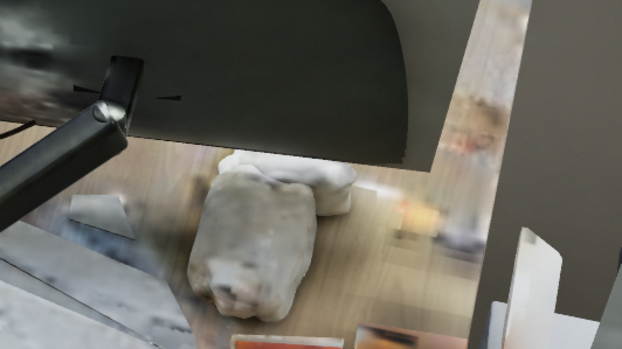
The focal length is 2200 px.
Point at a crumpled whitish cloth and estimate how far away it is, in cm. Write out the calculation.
Position in the image: (274, 242)
Edge pixels: (201, 216), (313, 246)
Span in pixels = sqrt((313 - 201)**2 + (246 - 216)**2) = 116 px
Real span ~ 12.7 cm
Distance from the camera = focal length * real span / span in pixels = 2200 * 12.7 / 116 = 240.9 cm
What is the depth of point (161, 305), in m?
2.357
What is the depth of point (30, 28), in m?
2.190
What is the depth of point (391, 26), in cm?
219.0
